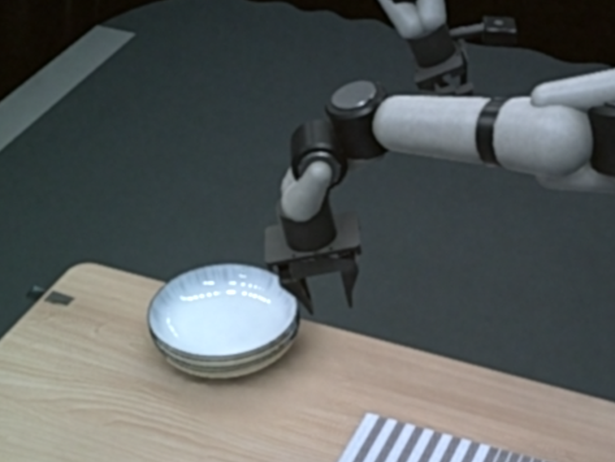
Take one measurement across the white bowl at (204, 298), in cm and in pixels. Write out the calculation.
Actual size ~ 17.9 cm
Opposite edges: (148, 312), (296, 312)
Size in the image = 296 - 148 = 148 px
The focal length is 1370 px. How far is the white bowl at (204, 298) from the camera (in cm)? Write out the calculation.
Depth = focal length * actual size / size in the image = 1370 * 17.9 / 148 = 165.7 cm
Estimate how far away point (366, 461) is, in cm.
152.3
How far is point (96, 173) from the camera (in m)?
3.157
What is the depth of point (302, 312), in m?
2.771
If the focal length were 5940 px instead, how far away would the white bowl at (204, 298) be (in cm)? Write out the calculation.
Depth = focal length * actual size / size in the image = 5940 * 17.9 / 148 = 718.4 cm
